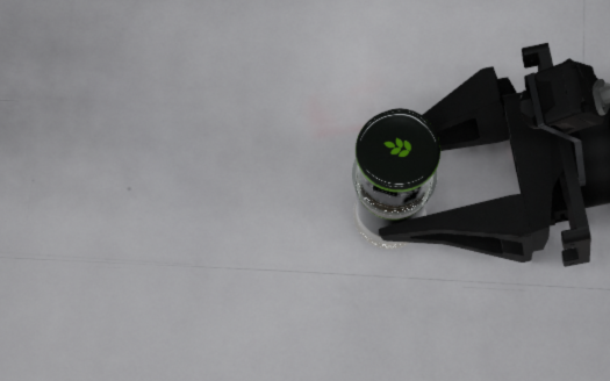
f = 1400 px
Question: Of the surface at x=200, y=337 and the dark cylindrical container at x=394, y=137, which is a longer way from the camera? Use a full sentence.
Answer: Checking the surface at x=200, y=337 against the dark cylindrical container at x=394, y=137, the farther from the camera turns out to be the surface at x=200, y=337.

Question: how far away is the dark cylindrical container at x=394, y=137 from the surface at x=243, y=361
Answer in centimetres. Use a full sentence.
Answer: The vector from the surface at x=243, y=361 to the dark cylindrical container at x=394, y=137 has a length of 17.8 cm.

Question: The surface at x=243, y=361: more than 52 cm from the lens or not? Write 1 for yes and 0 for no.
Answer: 1

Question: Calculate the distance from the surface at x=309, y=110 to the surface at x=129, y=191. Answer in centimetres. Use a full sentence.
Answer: distance from the surface at x=309, y=110 to the surface at x=129, y=191 is roughly 11.2 cm

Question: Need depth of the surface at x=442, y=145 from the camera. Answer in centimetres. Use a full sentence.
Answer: The z-distance from the camera to the surface at x=442, y=145 is 73.0 cm.

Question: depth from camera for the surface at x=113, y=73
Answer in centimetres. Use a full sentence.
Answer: The camera sees the surface at x=113, y=73 at a depth of 81.4 cm.

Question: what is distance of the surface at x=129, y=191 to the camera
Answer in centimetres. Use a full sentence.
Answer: The camera is separated from the surface at x=129, y=191 by 79.4 cm.

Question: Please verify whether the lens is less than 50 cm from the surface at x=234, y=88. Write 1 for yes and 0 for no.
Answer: 0

